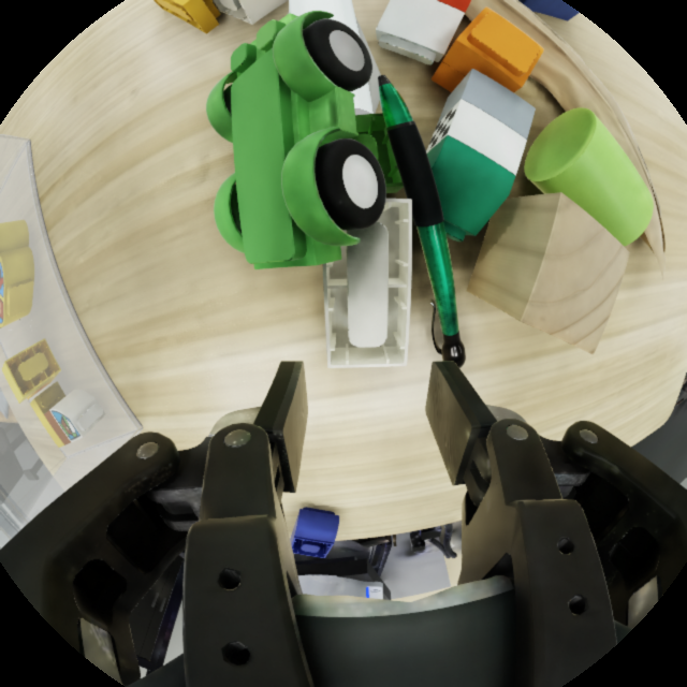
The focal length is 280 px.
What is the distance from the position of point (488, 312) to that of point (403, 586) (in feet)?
2.130

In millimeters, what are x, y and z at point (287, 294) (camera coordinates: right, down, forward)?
(-27, -24, 134)

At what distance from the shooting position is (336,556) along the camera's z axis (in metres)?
0.376

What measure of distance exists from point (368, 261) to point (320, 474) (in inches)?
5.89

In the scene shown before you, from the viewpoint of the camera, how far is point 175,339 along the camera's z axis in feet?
0.468

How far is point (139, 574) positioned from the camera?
0.104 ft

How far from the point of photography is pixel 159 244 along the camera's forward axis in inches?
4.80

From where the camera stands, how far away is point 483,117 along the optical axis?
73mm

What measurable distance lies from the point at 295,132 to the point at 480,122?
70 mm

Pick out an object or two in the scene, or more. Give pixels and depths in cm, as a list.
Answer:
- wooden block (557, 264): 7.6 cm
- green toy car (332, 185): 6.2 cm
- orange block (463, 59): 6.4 cm
- green black pen (440, 267): 10.4 cm
- blue toy block (311, 537): 18.0 cm

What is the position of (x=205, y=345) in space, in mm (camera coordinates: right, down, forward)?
(-77, 1, 144)

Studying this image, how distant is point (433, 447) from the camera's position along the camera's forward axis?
17.1 centimetres

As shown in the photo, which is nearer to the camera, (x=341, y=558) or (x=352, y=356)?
(x=352, y=356)

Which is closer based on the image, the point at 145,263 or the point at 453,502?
the point at 145,263

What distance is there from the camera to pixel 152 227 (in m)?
0.118

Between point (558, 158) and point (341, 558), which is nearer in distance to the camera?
point (558, 158)

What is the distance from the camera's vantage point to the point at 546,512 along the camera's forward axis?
2.7 centimetres

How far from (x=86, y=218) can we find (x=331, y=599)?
21.5 centimetres
